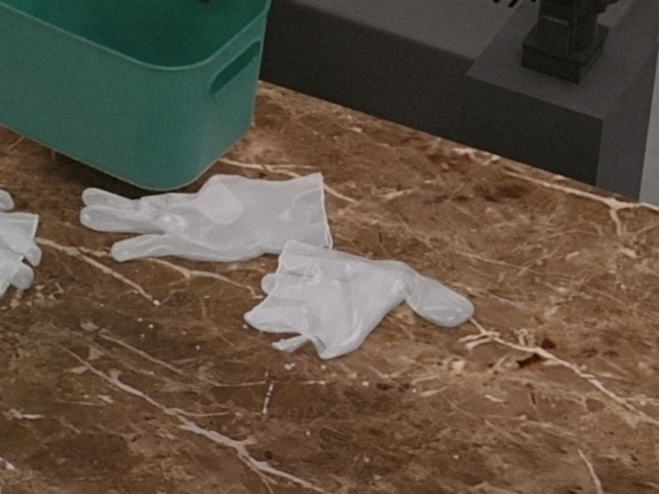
**Question:** Compute the norm of the vector from the teal container near 94,36 to the white folded glove near 312,280. I need it in m. Round it.
**Answer:** about 0.3 m

**Question:** depth of the teal container near 94,36
I need it in m. Round it.
**Answer:** about 3.3 m

**Question:** i need the depth for the white folded glove near 312,280
I need it in m. Round it.
**Answer:** about 3.1 m

**Question:** What's the distance between pixel 47,431 and pixel 285,148 (m)? Round it.
**Answer:** about 0.4 m

**Question:** depth of pixel 398,234
I need it in m. Round it.
**Answer:** about 3.2 m

**Question:** depth of pixel 285,148
I need it in m. Round it.
**Answer:** about 3.3 m

**Question:** Find the depth of pixel 83,226. I need it in m. Round it.
**Answer:** about 3.2 m

**Question:** depth of pixel 178,365
I need it in m. Round it.
**Answer:** about 3.0 m

